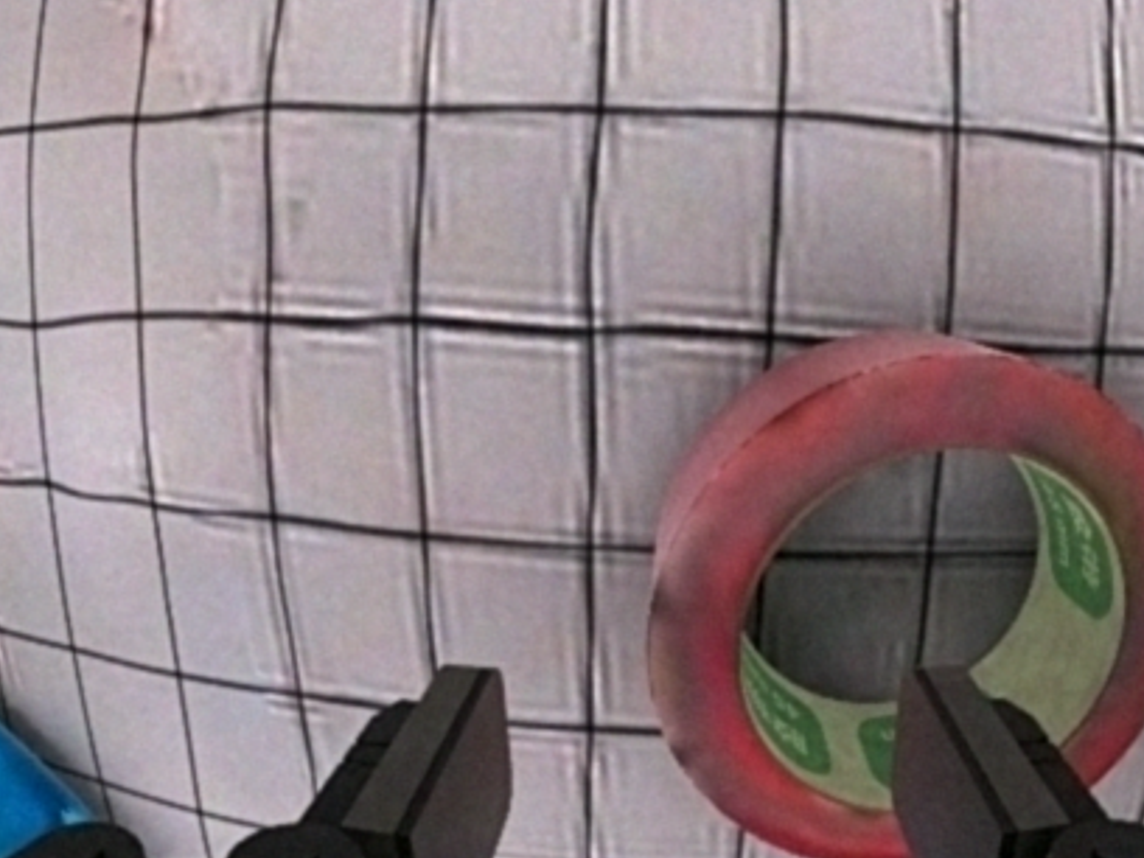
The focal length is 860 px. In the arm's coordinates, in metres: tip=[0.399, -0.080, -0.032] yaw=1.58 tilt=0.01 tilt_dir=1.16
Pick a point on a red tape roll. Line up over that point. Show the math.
Red tape roll: at (747, 724)
Spot straight below the gripper: (697, 602)
Offset right in the picture: about 0.009 m
Offset up in the picture: about -0.025 m
Picture right, in the arm's axes = (cos(yaw), sin(yaw)) = (cos(1.58), sin(1.58)) = (-0.009, 1.000)
Picture up, in the arm's axes = (-sin(yaw), cos(yaw)) = (-1.000, -0.009)
Move = offset right * picture right + offset up * picture up = 0.009 * (-0.009, 1.000) + (-0.025) * (-1.000, -0.009) = (0.025, 0.009) m
Goal = tip + move = (0.399, -0.080) + (0.025, 0.009) = (0.424, -0.071) m
Length of the move = sqrt(0.025^2 + 0.009^2) = 0.027 m
Lined up before the move (within 0.02 m)? 0.027 >= 0.02, so no
